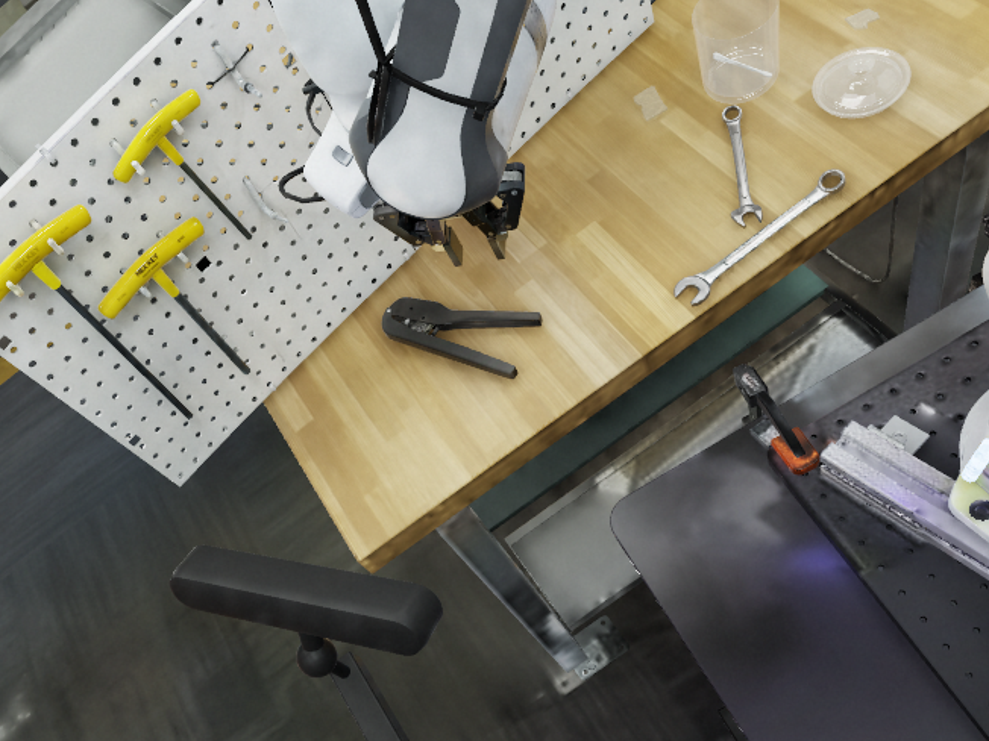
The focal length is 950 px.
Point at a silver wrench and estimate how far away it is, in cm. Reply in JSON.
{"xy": [693, 281], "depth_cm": 98.5}
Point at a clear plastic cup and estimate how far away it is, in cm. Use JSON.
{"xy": [753, 11], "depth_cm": 103.7}
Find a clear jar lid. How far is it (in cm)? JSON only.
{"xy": [865, 94], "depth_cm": 98.9}
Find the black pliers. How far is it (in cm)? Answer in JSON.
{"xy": [422, 318], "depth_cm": 109.0}
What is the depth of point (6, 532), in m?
2.29
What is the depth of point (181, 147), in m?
0.89
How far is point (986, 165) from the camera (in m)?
1.06
